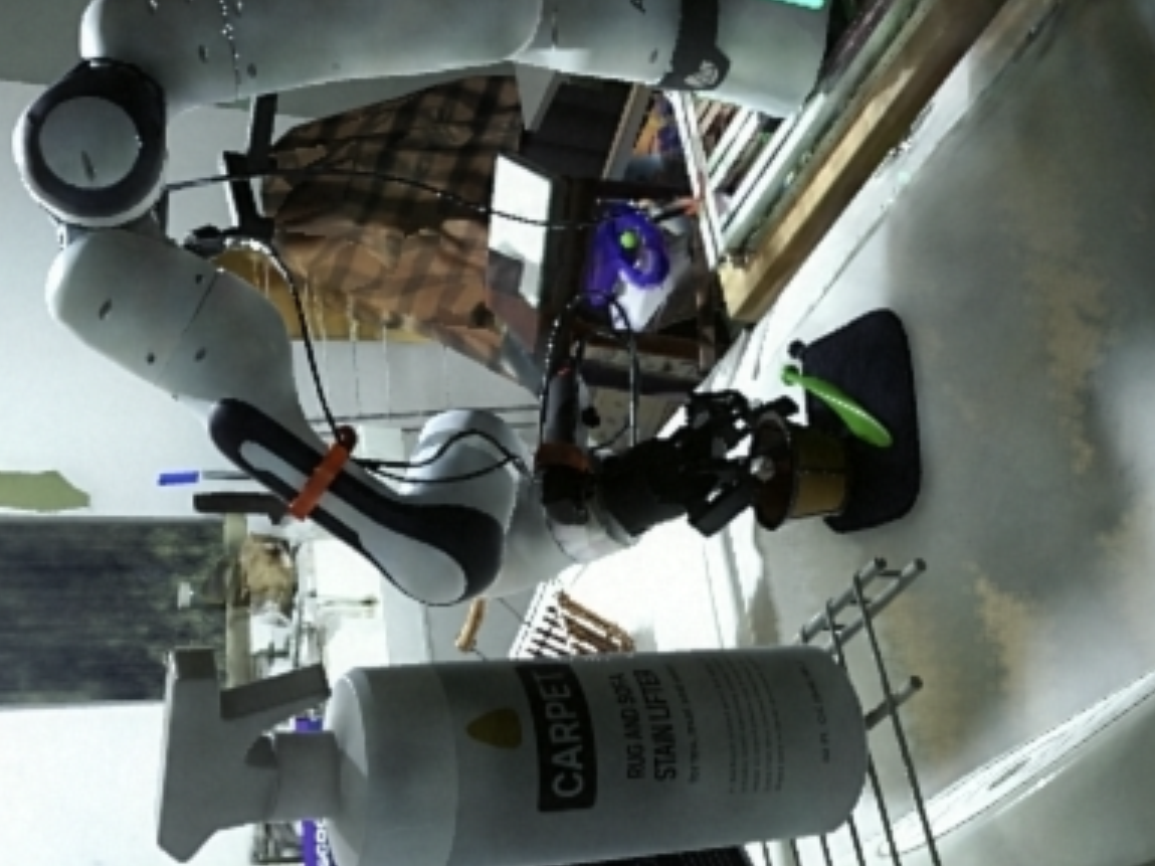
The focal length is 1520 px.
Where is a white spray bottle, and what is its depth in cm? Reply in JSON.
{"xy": [625, 761], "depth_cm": 56.4}
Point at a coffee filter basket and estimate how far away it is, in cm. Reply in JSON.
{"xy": [800, 487], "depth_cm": 117.5}
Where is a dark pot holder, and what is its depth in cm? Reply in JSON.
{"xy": [885, 487], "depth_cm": 116.6}
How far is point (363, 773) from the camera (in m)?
0.529
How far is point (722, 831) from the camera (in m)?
0.591
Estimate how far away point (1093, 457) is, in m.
0.959
